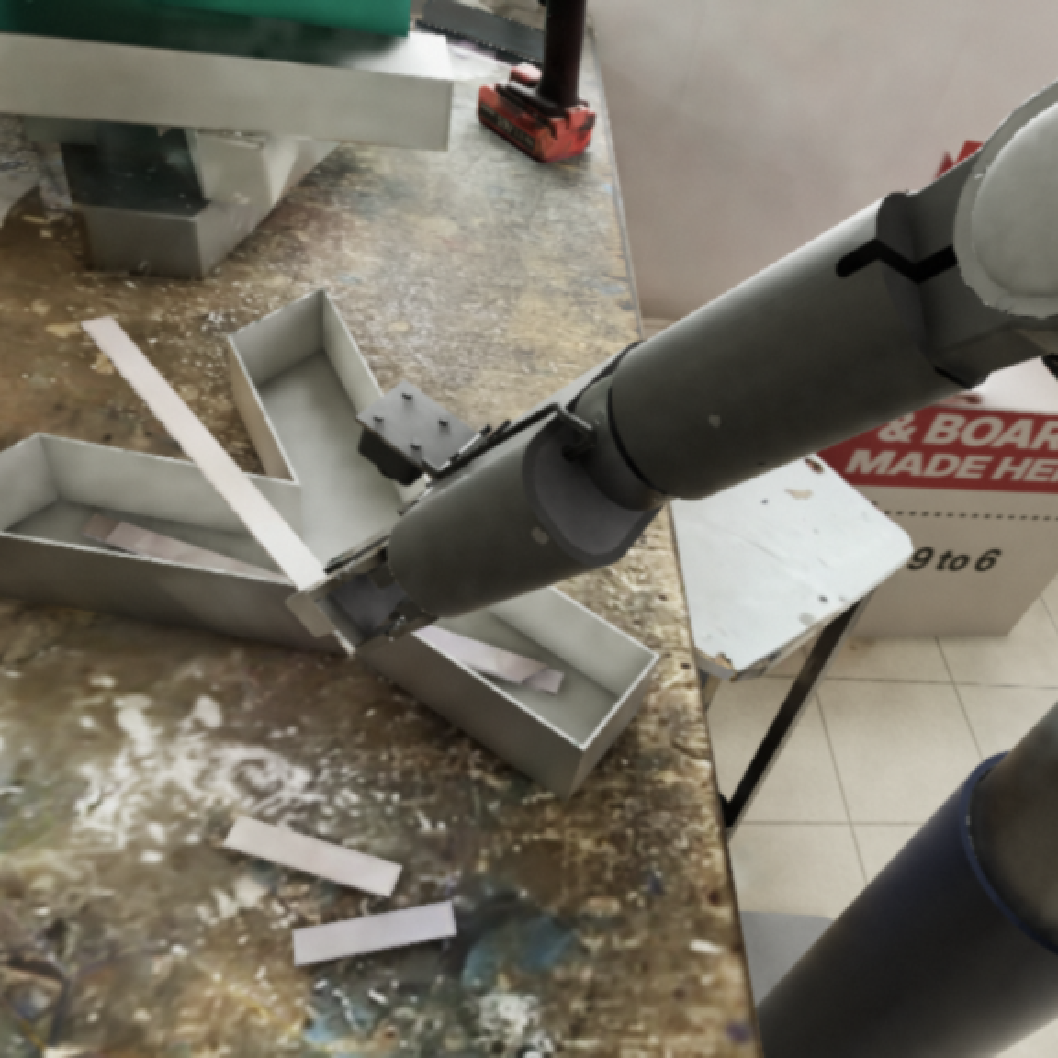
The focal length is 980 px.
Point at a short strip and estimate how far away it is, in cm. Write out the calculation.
Position in the image: (390, 924)
Edges: (293, 949), (453, 917)
Size in the image = sqrt((453 - 293)**2 + (949 - 917)**2) = 163 px
Real size ~ 6.8 cm
Depth = focal length * real size / size in the image = 980 * 6.8 / 163 = 40.9 cm
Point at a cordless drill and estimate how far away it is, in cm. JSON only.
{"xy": [555, 120], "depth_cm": 90.7}
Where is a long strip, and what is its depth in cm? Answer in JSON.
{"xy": [190, 441], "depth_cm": 49.5}
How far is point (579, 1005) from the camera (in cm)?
43.0
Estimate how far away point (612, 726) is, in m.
0.491
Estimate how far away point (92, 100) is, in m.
0.628
